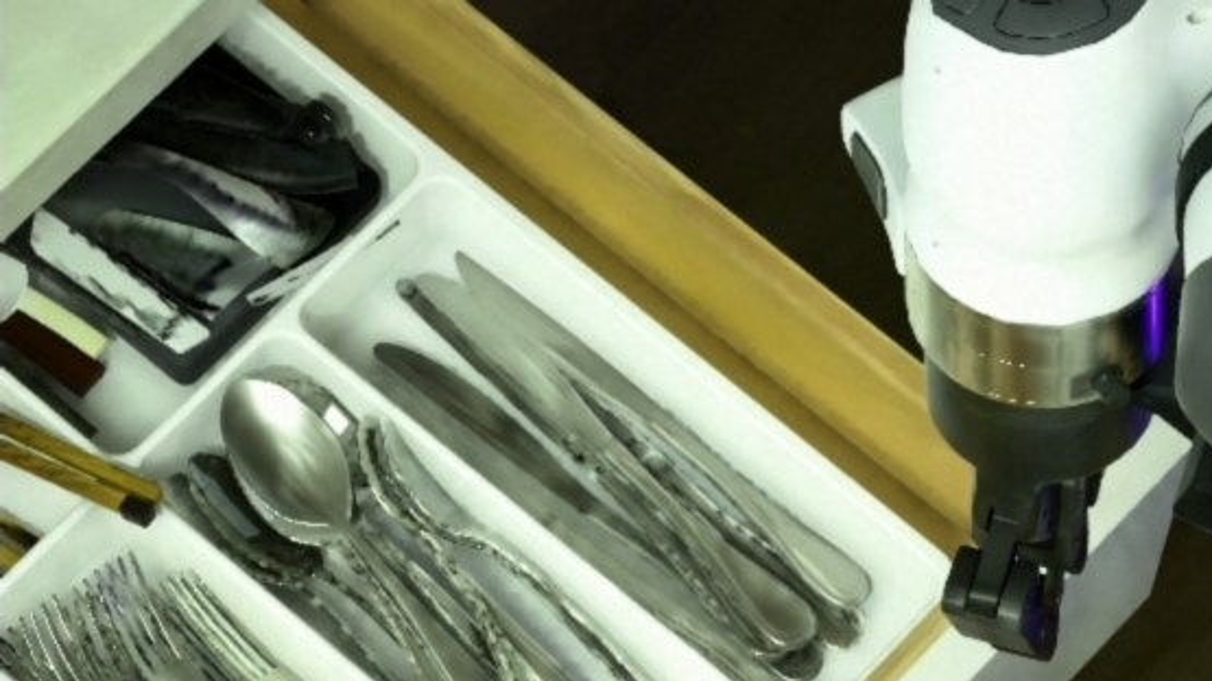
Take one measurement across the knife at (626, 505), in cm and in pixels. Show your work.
True span ≈ 22.2 cm
Endpoints: (405, 279), (777, 659)
Apparent span = √((777 - 405)² + (659 - 279)²) = 532 px
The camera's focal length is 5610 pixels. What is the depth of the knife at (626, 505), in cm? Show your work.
Distance from the camera = focal length · true span / apparent span = 5610 · 22.2 / 532 = 234.1 cm
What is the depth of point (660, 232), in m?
2.238
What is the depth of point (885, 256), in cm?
313.0
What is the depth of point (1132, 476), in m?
2.145
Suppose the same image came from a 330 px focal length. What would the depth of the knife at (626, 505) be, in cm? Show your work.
Distance from the camera = focal length · true span / apparent span = 330 · 22.2 / 532 = 13.8 cm
